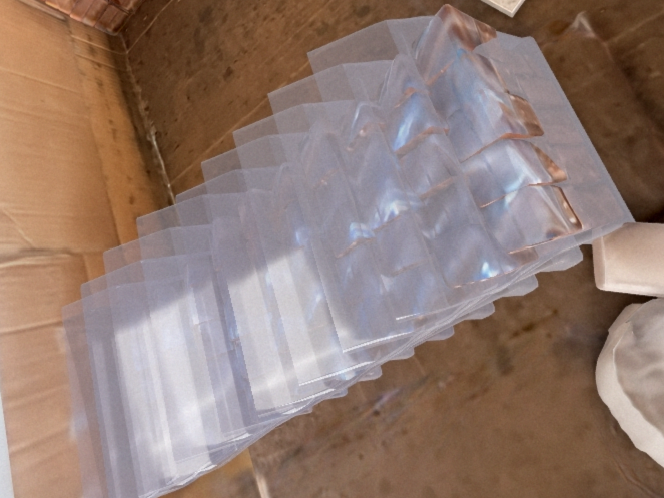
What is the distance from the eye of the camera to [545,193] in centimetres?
17.6

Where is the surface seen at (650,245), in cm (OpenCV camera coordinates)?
(19.9, -0.6, 20.1)

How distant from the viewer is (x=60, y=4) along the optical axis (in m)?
0.485

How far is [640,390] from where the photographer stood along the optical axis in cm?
21.3

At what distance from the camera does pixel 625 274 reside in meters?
0.205

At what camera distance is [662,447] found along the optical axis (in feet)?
0.697

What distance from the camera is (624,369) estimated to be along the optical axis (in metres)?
0.214

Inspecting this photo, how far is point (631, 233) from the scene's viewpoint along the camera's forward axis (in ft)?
0.677

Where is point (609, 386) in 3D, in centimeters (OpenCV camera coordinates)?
(18.5, 8.5, 22.8)

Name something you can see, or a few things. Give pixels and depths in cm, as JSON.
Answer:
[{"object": "clear plastic packaging", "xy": [427, 117], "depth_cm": 17.9}]

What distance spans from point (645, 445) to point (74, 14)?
2.719 feet

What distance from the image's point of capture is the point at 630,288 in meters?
0.207
